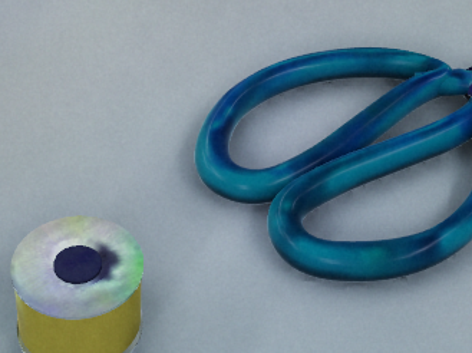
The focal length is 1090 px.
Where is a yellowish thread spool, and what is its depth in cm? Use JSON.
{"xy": [82, 307], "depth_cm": 30.3}
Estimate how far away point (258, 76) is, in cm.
40.9
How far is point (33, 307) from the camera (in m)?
0.302
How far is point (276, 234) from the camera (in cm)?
35.2
